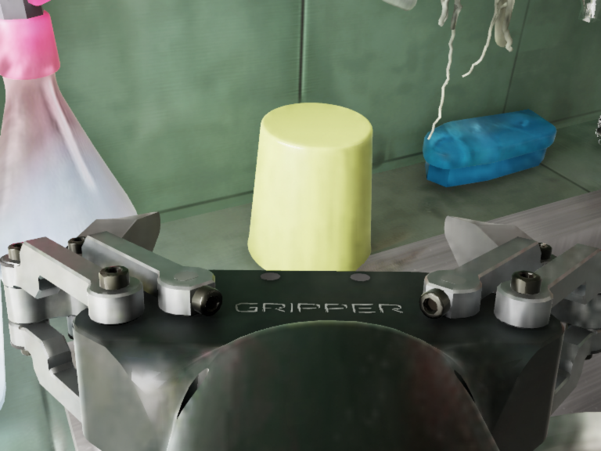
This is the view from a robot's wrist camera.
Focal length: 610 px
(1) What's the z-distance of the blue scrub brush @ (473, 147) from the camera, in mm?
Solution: 464 millimetres.
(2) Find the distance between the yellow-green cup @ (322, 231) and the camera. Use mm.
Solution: 356 millimetres.
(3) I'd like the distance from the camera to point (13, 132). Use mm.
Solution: 302 millimetres.
